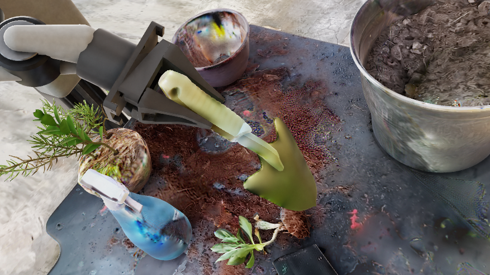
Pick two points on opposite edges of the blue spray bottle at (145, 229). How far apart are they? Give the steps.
Physical size ≈ 7.8 cm
Edge pixels: (135, 245), (165, 202)
Size in pixels = √((165 - 135)² + (245 - 202)²) = 52 px
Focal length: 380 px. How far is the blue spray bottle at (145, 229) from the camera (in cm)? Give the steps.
Depth = focal length · physical size / size in pixels = 380 · 7.8 / 52 = 57.0 cm
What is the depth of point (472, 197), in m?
0.57
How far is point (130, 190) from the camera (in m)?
0.69
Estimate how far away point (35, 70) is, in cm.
36.3
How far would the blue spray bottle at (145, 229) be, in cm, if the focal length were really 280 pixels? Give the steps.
Depth = focal length · physical size / size in pixels = 280 · 7.8 / 52 = 42.0 cm
